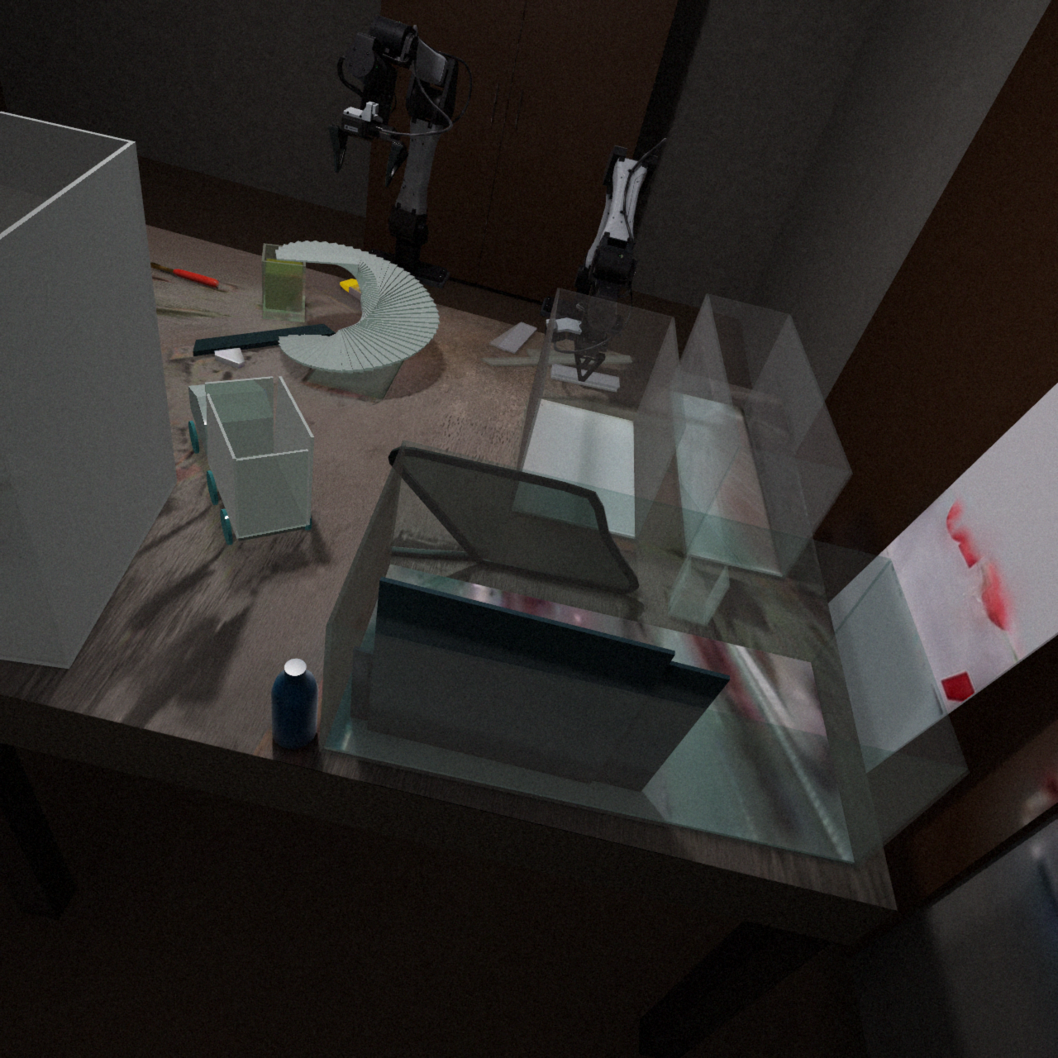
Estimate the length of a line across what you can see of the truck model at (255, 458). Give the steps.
Physical size ≈ 23.4 cm
Opposite edges: (241, 379), (270, 535)
Apparent size = √((270 − 241)² + (535 − 379)²) = 159 px
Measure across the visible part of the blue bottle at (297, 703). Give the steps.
Physical size ≈ 5.1 cm
Opposite edges: (271, 703), (318, 703)
Apparent size = 318 − 271 = 47 px
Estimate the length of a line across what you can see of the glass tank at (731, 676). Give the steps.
Physical size ≈ 71.8 cm
Opposite edges: (340, 591), (952, 724)
Apparent size = √((952 − 340)² + (724 − 591)²) = 626 px
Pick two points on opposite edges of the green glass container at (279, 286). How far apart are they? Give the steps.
Physical size ≈ 8.5 cm
Opposite edges: (262, 282), (305, 282)
Apparent size = 305 − 262 = 43 px
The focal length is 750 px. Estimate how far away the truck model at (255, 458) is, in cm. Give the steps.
Depth = focal length × physical size / apparent size = 750 × 23.4 / 159 = 110.4 cm
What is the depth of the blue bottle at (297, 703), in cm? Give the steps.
Depth = focal length × physical size / apparent size = 750 × 5.1 / 47 = 81.4 cm
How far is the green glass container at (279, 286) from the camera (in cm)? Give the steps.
Depth = focal length × physical size / apparent size = 750 × 8.5 / 43 = 148.3 cm
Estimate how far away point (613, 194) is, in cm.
152.2
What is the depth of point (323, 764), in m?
0.889
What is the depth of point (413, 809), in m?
0.912
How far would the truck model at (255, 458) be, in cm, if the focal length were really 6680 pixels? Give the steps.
Depth = focal length × physical size / apparent size = 6680 × 23.4 / 159 = 983.1 cm
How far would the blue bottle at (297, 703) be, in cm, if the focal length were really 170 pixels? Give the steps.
Depth = focal length × physical size / apparent size = 170 × 5.1 / 47 = 18.4 cm
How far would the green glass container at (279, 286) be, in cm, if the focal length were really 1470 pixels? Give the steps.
Depth = focal length × physical size / apparent size = 1470 × 8.5 / 43 = 290.6 cm
